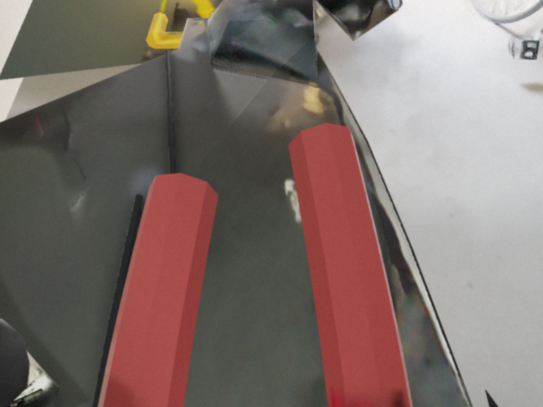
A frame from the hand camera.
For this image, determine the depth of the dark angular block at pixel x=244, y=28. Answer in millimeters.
Estimated at 444 millimeters.

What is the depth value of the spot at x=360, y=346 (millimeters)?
That's 87 millimeters.

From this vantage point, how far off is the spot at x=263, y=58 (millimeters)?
456 millimeters from the camera.

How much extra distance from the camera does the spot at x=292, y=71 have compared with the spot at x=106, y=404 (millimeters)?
375 millimeters more distance.

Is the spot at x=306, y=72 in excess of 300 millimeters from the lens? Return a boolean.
true

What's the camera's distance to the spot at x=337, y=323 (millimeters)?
89 millimeters.

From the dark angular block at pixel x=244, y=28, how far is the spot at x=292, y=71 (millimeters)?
My estimate is 55 millimeters.

